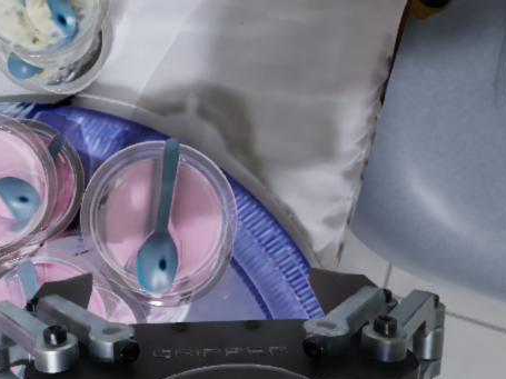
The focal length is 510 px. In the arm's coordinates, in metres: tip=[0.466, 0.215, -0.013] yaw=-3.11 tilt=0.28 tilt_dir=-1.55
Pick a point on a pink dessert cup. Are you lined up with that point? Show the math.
Pink dessert cup: at (169, 236)
Where the gripper would land: (198, 269)
Error right in the image ≈ -0.014 m
Error up in the image ≈ 0.016 m
Image right, in the arm's axes = (cos(yaw), sin(yaw)) = (cos(-3.11), sin(-3.11)) = (-1.000, -0.032)
Image up, in the arm's axes = (-sin(yaw), cos(yaw)) = (0.032, -1.000)
Move = error right · image right + error up · image up = -0.014 · (-1.000, -0.032) + 0.016 · (0.032, -1.000) = (0.015, -0.016) m
Target = tip + move = (0.466, 0.215) + (0.015, -0.016) = (0.481, 0.199) m
Distance to move = √(0.015² + (-0.016)²) = 0.022 m
Lined up (within 0.02 m)? 0.022 ≥ 0.02, so no
